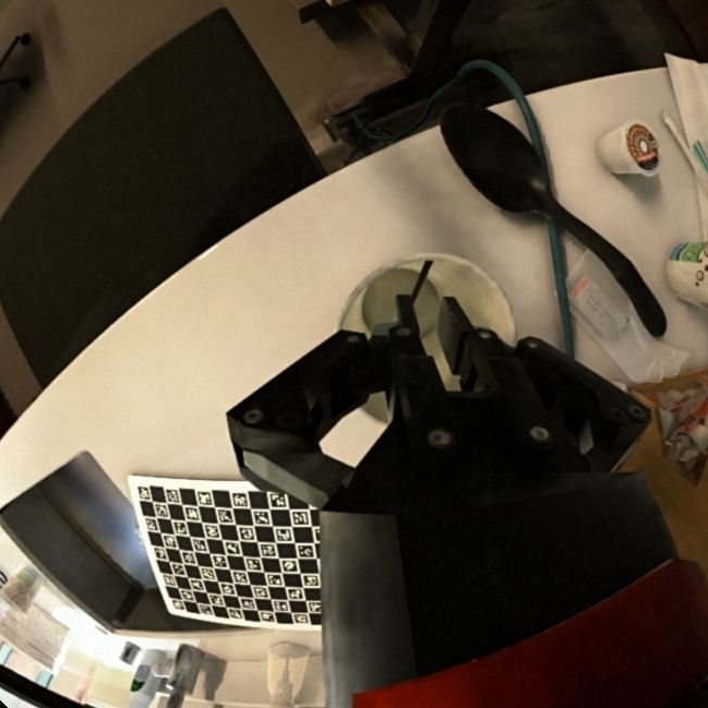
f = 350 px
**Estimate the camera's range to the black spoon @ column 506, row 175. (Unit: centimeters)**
22.6 centimeters.

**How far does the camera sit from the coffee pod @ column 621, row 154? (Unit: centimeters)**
18.7 centimeters.

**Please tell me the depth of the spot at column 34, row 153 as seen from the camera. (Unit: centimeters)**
90.9 centimeters.

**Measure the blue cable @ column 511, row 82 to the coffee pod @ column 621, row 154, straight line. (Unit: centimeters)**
10.6 centimeters.

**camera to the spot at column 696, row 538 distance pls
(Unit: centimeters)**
16.5 centimeters.

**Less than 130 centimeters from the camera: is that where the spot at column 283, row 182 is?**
Yes.

